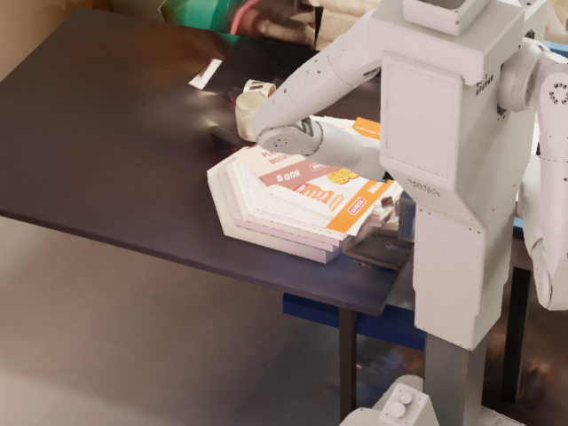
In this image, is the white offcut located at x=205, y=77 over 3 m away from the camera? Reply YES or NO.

YES

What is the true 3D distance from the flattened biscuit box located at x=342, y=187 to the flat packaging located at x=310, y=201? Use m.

0.11 m

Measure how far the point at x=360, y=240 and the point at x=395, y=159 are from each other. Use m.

1.01 m

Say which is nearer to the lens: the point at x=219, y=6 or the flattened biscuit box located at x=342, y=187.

the flattened biscuit box located at x=342, y=187

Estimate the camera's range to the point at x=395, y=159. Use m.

2.71 m

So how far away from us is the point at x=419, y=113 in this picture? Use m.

2.60 m

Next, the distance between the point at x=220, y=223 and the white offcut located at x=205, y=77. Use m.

0.79 m

